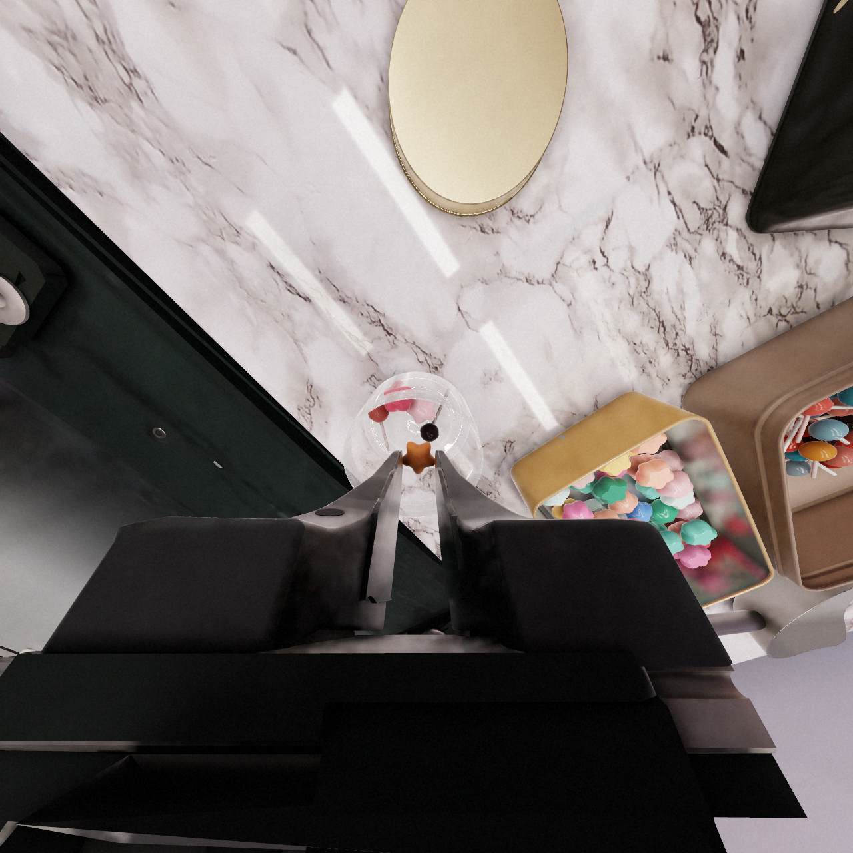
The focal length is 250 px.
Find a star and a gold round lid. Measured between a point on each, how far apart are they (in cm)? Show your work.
Star: pixel (421, 452), depth ≈ 14.2 cm
Gold round lid: pixel (482, 79), depth ≈ 11.4 cm
Offset across the image ≈ 17.4 cm
Depth offset = 14.2 - 11.4 = 2.8 cm
Total distance = √(offset across the image² + depth offset²) = √(17.4² + 2.8²) = 17.6 cm
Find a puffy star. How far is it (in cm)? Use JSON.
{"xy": [662, 475], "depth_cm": 18.2}
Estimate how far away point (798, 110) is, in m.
0.12
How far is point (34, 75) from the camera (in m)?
0.12
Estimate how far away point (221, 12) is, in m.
0.12
